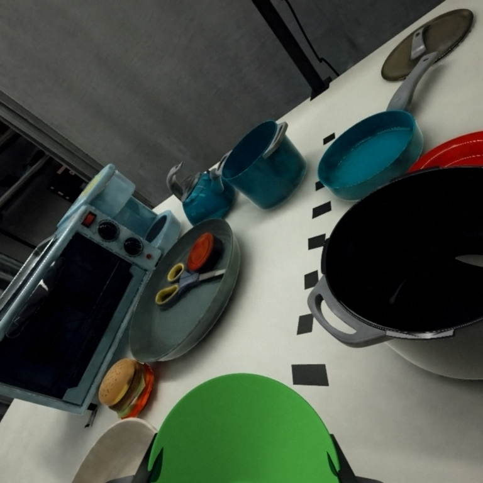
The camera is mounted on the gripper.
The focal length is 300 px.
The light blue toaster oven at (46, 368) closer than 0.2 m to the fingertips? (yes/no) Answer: no
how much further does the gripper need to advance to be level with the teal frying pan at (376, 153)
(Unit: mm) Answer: 188 mm
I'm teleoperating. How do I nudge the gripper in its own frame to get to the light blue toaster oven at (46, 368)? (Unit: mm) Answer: left by 299 mm, down by 68 mm, forward by 309 mm
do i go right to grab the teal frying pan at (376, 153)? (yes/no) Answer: yes
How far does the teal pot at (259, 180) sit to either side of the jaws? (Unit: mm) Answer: right by 24 mm
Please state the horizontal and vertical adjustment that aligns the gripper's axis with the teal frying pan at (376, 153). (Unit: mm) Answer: right by 159 mm, up by 223 mm
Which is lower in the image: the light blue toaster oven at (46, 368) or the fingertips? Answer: the fingertips
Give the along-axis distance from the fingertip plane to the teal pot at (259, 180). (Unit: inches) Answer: 10.0 in
